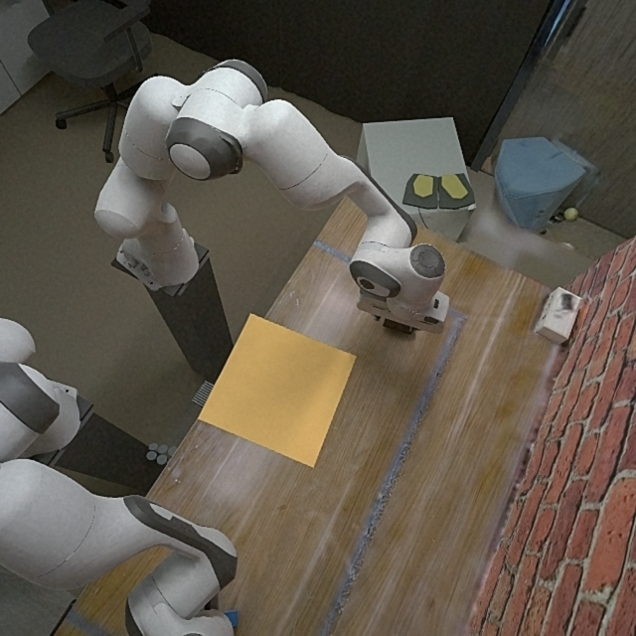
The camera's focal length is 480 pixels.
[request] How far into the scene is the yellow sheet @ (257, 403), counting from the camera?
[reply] roughly 117.8 cm
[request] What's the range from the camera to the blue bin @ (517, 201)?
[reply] roughly 215.6 cm
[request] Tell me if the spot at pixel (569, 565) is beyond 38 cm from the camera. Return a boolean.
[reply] true
